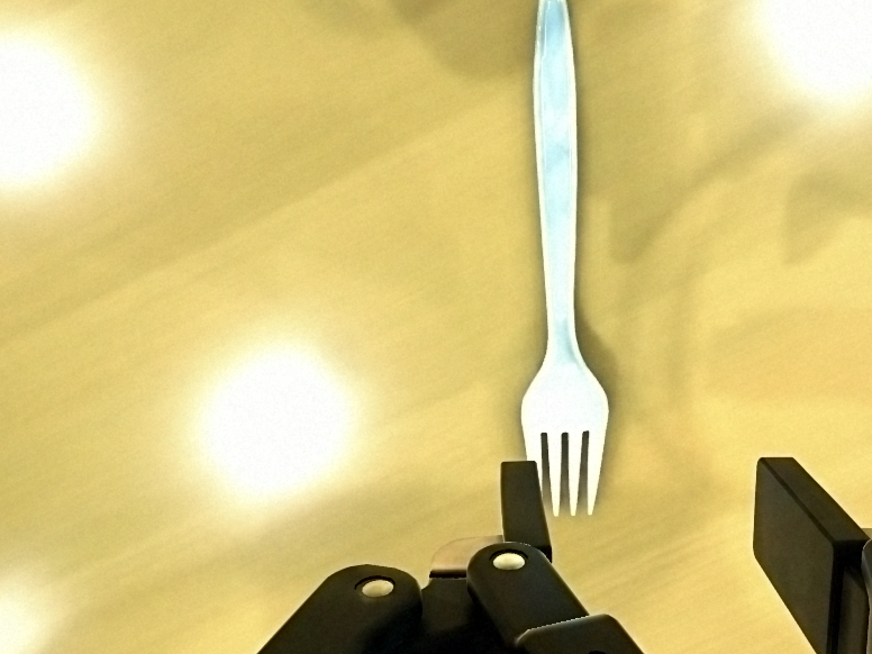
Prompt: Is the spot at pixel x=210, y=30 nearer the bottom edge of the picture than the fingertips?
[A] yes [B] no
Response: [B] no

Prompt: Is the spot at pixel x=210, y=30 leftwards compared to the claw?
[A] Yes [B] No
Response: [A] Yes

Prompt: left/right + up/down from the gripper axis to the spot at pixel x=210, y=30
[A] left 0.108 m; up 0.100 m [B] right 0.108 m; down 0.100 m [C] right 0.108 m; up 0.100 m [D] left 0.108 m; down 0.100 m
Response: [A] left 0.108 m; up 0.100 m

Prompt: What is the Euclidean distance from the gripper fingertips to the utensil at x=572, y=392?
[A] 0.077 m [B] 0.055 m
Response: [A] 0.077 m

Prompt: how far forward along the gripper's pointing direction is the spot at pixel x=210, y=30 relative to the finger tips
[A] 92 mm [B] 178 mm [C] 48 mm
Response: [A] 92 mm

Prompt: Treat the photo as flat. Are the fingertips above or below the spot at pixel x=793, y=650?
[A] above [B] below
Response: [A] above

